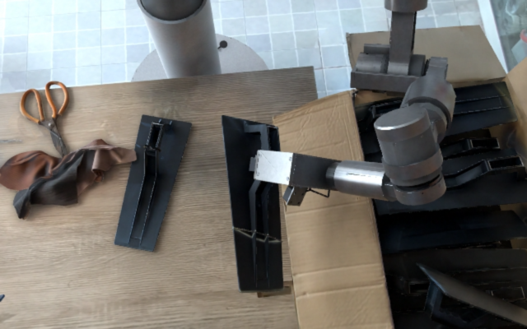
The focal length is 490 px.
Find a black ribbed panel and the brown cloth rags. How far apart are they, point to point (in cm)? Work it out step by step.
Black ribbed panel: at (248, 225), depth ≈ 81.3 cm
Brown cloth rags: at (21, 174), depth ≈ 108.8 cm
Gap in the image plane ≈ 52.0 cm
Depth gap = 108.8 − 81.3 = 27.5 cm
Distance = √(gap in the image plane² + depth gap²) = √(52.0² + 27.5²) = 58.8 cm
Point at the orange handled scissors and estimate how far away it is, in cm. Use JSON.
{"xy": [54, 132], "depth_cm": 111.1}
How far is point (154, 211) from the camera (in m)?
1.068
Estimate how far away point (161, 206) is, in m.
1.071
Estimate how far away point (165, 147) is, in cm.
110.7
